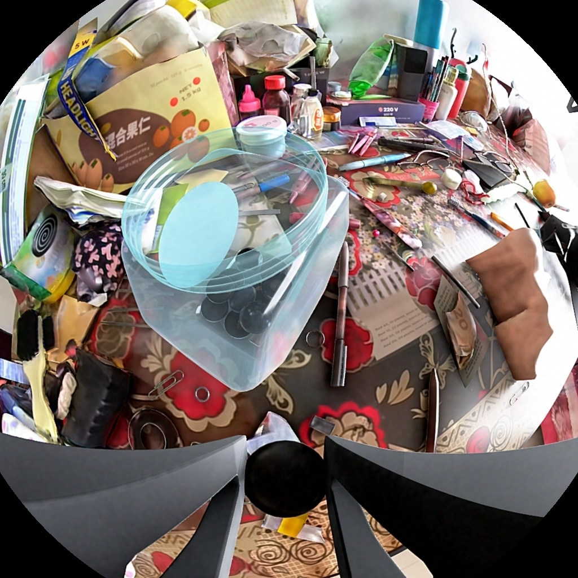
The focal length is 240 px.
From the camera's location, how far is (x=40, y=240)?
16.6 cm

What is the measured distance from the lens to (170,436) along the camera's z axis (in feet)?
0.501

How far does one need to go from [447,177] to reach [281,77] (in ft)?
0.925

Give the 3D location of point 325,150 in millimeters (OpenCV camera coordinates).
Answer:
(55, -205, 307)

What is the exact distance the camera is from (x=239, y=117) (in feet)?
0.993

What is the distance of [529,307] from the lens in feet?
0.464

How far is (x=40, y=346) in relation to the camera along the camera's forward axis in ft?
0.539

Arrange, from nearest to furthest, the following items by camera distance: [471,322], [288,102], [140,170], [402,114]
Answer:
[471,322], [140,170], [288,102], [402,114]

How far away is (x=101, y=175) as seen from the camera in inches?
8.81

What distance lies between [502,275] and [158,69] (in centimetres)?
40.8

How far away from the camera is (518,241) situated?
0.143 m

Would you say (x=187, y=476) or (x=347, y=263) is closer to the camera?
(x=187, y=476)

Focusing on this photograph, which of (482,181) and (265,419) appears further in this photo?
(482,181)

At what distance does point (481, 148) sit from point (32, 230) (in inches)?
32.06

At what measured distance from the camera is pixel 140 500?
0.014 m

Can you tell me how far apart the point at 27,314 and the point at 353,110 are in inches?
23.38

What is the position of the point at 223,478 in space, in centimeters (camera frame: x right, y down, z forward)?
(-1.4, 4.0, 3.7)
